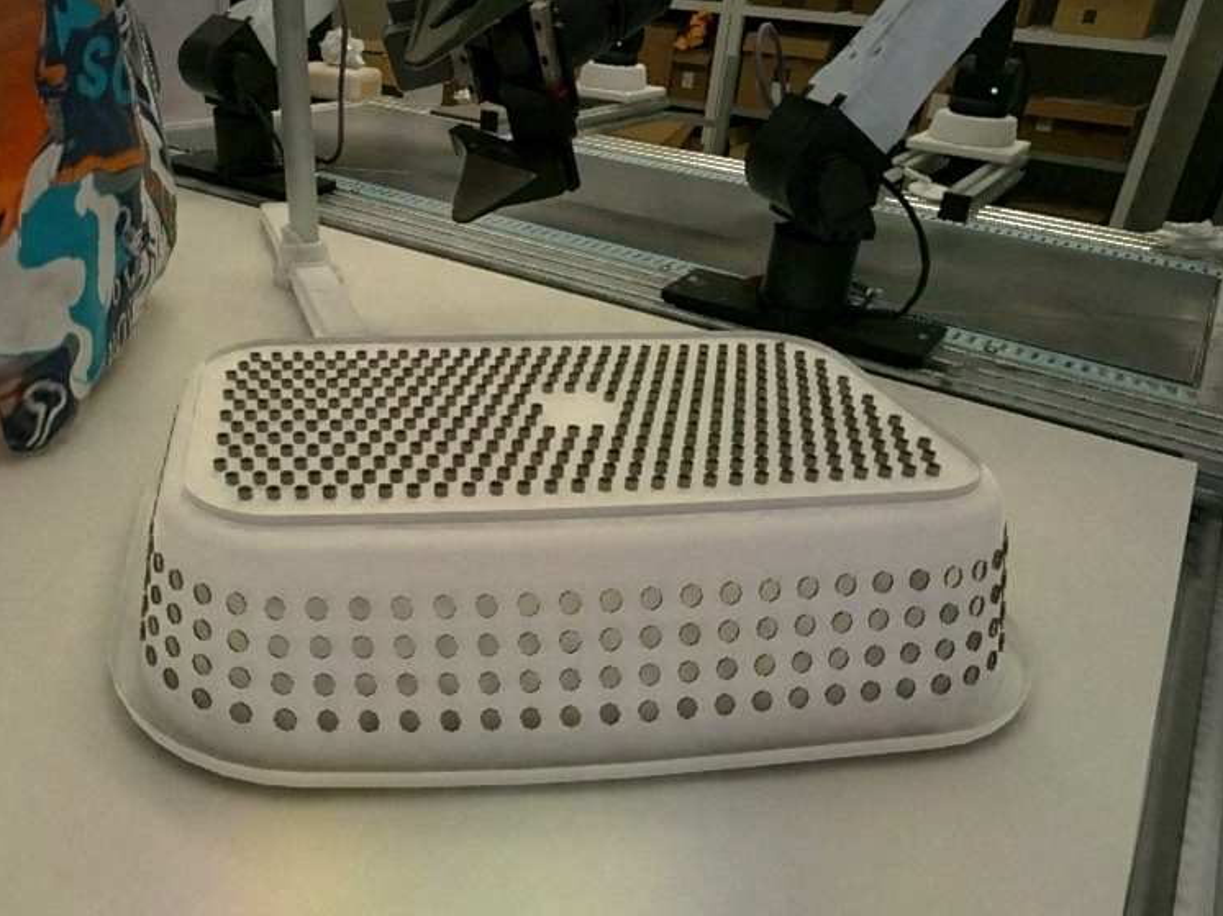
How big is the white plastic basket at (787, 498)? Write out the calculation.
Actual span ≈ 31.4 cm
Edges: (124, 566), (1008, 550)
Span in the image = √((1008 − 124)² + (566 − 550)²) = 884 px
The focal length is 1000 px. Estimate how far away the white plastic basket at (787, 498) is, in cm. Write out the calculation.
Depth = focal length × actual span / span in the image = 1000 × 31.4 / 884 = 35.5 cm
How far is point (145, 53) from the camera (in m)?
0.701
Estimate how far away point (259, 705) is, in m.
0.335
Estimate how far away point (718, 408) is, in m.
0.412
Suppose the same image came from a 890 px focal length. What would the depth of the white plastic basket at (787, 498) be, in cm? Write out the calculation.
Depth = focal length × actual span / span in the image = 890 × 31.4 / 884 = 31.6 cm
